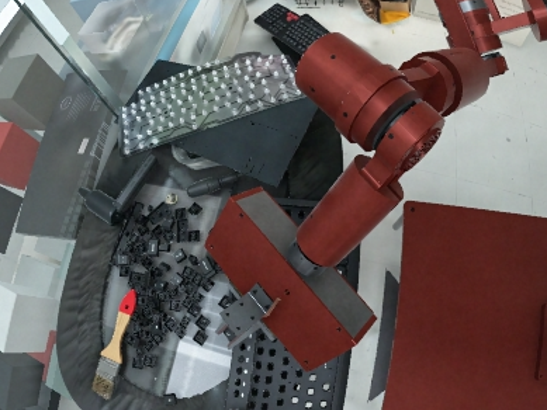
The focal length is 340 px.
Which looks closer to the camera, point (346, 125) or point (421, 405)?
point (346, 125)

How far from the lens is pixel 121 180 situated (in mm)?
535

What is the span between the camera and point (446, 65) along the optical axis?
243mm

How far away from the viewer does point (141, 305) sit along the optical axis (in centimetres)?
46.0

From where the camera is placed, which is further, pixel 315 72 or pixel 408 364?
pixel 408 364

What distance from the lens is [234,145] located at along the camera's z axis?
1.570ft

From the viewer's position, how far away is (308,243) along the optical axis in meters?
0.249

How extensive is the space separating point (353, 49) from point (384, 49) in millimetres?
1099

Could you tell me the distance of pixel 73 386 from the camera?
42.3 centimetres

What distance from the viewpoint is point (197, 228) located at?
49.7cm

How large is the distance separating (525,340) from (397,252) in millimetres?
428

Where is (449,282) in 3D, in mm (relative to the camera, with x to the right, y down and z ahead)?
(356, 153, 605)

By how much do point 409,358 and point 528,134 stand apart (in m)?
0.943

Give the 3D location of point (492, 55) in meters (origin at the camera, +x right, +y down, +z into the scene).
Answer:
(0.270, -0.180, 0.324)

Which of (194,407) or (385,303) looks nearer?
(194,407)

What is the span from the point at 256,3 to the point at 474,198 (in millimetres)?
1132

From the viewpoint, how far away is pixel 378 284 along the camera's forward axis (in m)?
0.866
